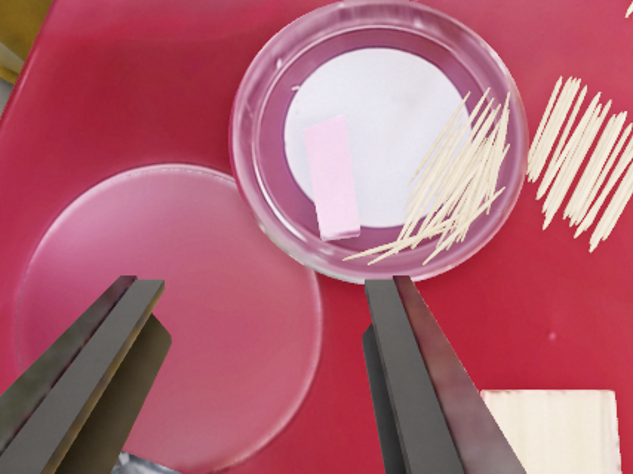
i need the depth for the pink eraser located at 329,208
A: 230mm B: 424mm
A

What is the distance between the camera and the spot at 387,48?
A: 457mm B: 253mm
B

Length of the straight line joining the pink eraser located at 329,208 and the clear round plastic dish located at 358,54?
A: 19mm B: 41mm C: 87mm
C

